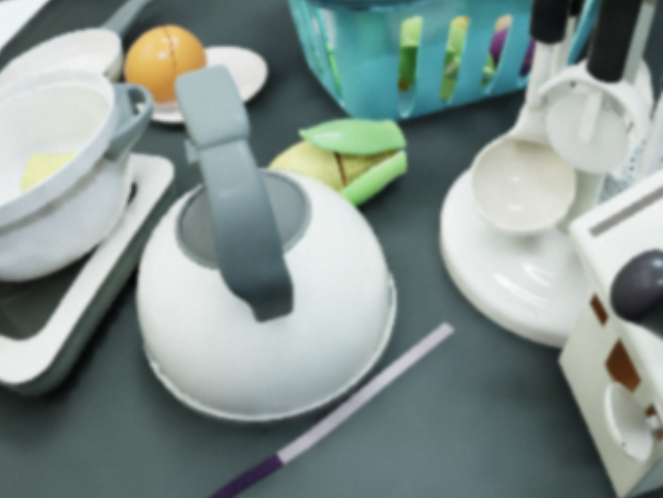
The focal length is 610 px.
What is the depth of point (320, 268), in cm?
23.7
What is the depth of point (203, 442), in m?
0.26
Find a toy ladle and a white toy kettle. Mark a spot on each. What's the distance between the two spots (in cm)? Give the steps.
Toy ladle: at (530, 191), depth ≈ 29.2 cm
White toy kettle: at (318, 302), depth ≈ 23.7 cm
Offset across the image ≈ 11.4 cm
Depth offset = 29.2 - 23.7 = 5.5 cm
Total distance = sqrt(offset across the image^2 + depth offset^2) = sqrt(11.4^2 + 5.5^2) = 12.7 cm
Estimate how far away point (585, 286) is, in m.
0.29
